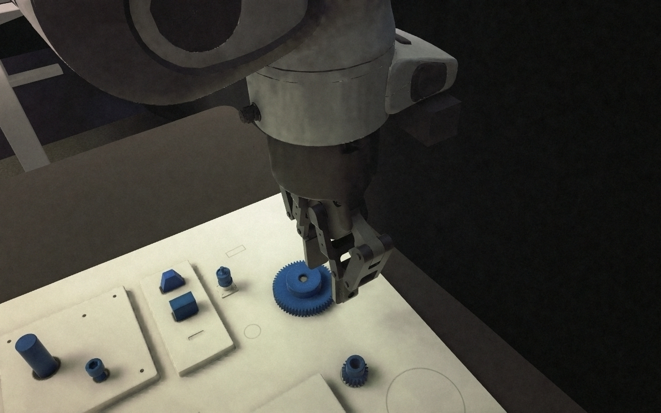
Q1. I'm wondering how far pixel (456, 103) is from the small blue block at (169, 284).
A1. Straight line: 311 mm.

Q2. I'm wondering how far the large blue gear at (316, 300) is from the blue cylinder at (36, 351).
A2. Straight line: 231 mm.

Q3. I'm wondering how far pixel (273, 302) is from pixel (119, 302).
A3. Straight line: 144 mm.

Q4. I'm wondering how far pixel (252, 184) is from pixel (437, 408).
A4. Straight line: 343 mm.

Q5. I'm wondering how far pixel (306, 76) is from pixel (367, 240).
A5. Straight line: 121 mm.

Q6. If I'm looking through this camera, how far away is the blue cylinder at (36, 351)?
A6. Roughly 368 mm from the viewpoint.

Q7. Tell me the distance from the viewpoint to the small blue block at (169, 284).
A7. Maybe 447 mm.

